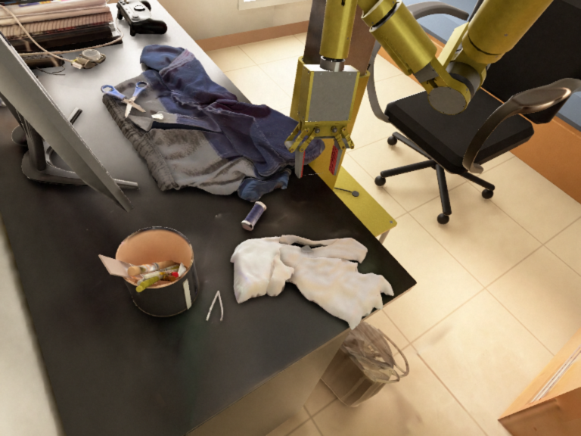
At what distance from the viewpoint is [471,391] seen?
1.314 meters

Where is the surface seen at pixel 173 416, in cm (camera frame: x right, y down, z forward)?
(-14.8, 25.2, 48.6)

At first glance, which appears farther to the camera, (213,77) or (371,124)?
(371,124)

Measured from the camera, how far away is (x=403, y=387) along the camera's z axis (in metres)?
1.292

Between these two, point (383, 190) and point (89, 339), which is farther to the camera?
point (383, 190)

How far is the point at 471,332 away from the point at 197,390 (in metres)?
1.264

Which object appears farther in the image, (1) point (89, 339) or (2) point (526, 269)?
(2) point (526, 269)

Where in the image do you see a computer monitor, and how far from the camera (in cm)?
(25, 84), 35.9 cm

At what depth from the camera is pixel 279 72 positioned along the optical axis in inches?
95.67

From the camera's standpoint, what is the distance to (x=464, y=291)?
1568 millimetres

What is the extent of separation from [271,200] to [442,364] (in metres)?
1.013

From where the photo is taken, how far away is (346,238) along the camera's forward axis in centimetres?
68.8

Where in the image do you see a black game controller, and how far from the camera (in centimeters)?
[138, 13], 104.0 centimeters

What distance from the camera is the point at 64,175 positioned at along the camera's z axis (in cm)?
68.9

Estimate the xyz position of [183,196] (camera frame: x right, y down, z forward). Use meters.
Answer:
(-0.200, -0.040, 0.715)

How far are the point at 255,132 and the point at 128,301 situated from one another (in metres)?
0.426

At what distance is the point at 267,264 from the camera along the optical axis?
615 millimetres

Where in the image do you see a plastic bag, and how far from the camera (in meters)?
(368,348), 1.065 meters

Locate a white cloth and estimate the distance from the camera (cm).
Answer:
(346, 295), 61.4 cm

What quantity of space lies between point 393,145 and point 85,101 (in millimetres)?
1628

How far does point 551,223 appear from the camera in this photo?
188.7cm
